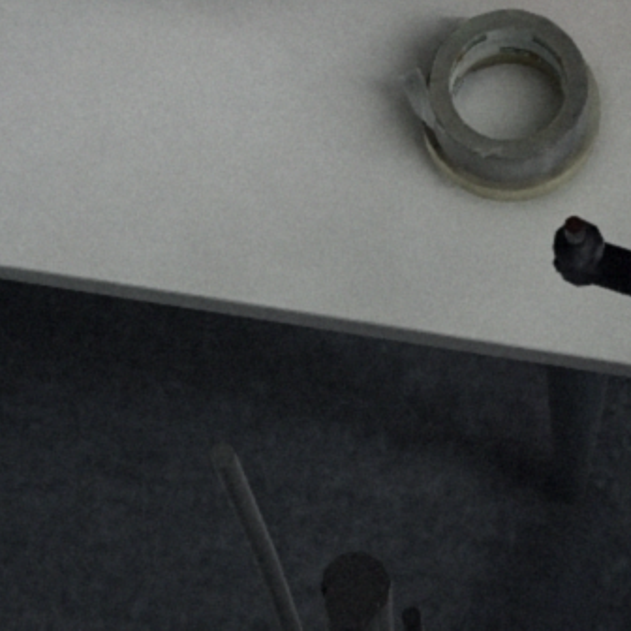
Hey, how wide's the grey tape roll at (x=536, y=46) (meters)?

0.11 meters.

What's the distance to the beige tape roll at (x=466, y=181) from the camera position (meters)?

2.62 meters.

Compute the depth of the grey tape roll at (x=536, y=46) in camera coordinates. (Unit: meters)

2.61 meters.

